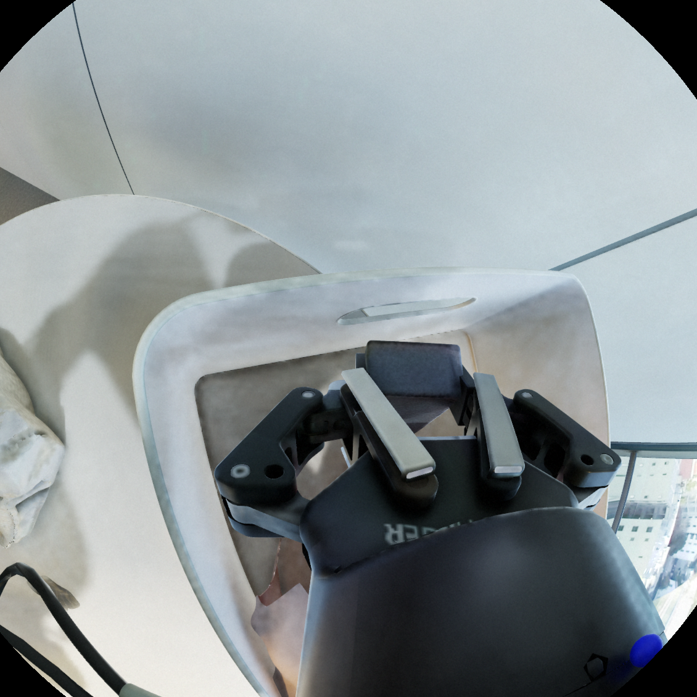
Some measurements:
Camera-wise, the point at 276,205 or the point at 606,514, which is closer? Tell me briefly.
The closer one is the point at 606,514.

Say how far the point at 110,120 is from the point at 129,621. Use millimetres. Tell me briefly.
They're about 928 mm apart.

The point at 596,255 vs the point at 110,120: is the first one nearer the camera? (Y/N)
Y

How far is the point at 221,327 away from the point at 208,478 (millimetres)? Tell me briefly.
The distance is about 134 mm.

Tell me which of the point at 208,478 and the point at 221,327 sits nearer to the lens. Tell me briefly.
The nearer one is the point at 221,327.

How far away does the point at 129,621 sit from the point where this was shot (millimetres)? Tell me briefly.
It's roughly 158 mm from the lens.

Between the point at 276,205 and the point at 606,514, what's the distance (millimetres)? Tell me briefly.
Best guess: 715 mm.

